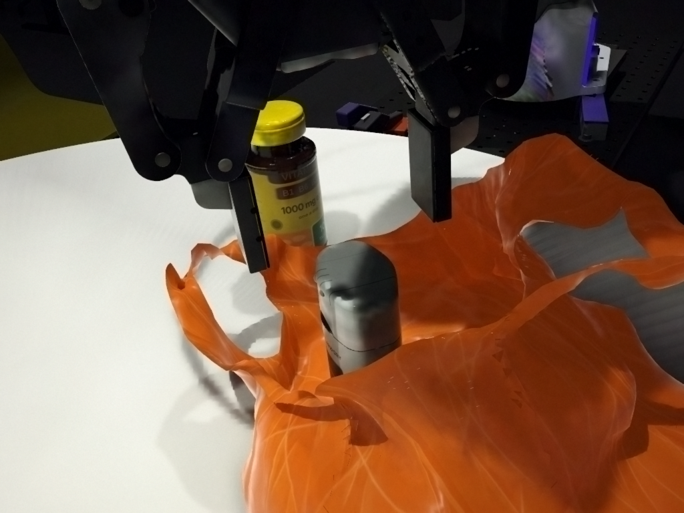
So how far away from us is the spot at 683,101 in this picture in cm? Just the number.

85.8

Of the two, the spot at 441,245 and the spot at 500,336, which is closest to the camera?

spot at 500,336

Please tell me the depth of the spot at 11,408 as seen from the camera. Measure in cm. Just the number.

38.8

